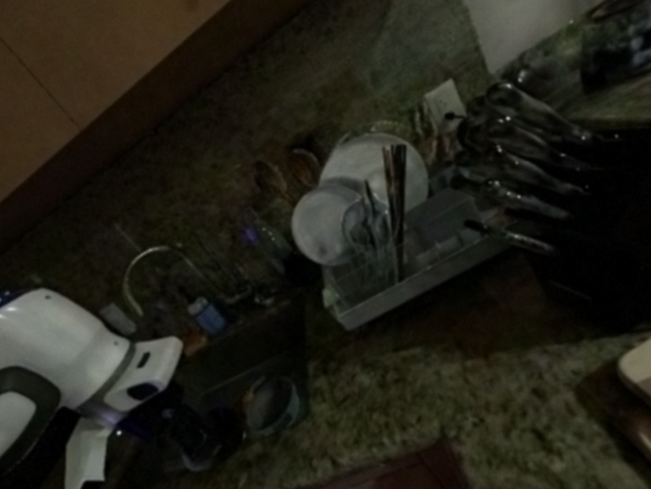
Please tell me the depth of the knife at (511, 142) as seen from the camera.
A) 12.4 inches
B) 22.2 inches
Answer: A)
Tell me how far it is between the knife at (511, 142) and the blue bottle at (205, 317).
A) 21.8 inches
B) 35.4 inches
Answer: B)
How far into the scene is the blue bottle at (205, 317), counting from the camera?
A) 113.8 inches
B) 36.6 inches
C) 64.6 inches
Answer: B)
Which one's nearer, pixel (575, 128) or the grey dish rack at (344, 292)?
A) the grey dish rack at (344, 292)
B) pixel (575, 128)
Answer: B)
